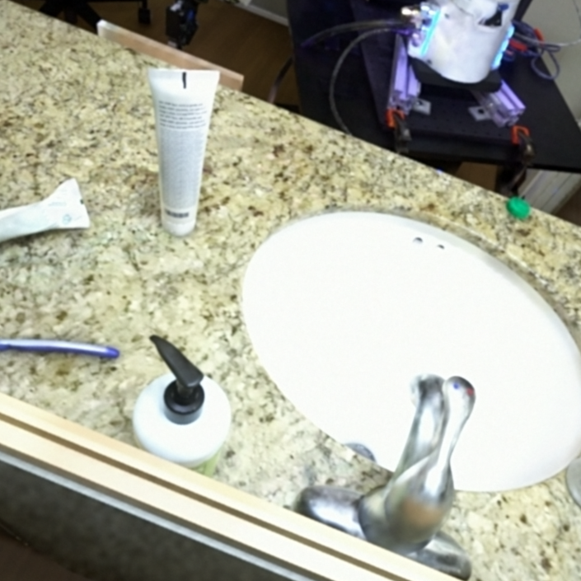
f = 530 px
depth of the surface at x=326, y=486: Around 46 cm.
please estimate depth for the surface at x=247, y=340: Around 54 cm.
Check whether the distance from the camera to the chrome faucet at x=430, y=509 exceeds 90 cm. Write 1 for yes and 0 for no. 0
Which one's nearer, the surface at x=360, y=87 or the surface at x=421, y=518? The surface at x=421, y=518.
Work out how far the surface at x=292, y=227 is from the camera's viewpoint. Around 69 cm.
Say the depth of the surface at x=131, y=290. Around 54 cm.
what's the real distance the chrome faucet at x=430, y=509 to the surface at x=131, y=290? Around 35 cm.
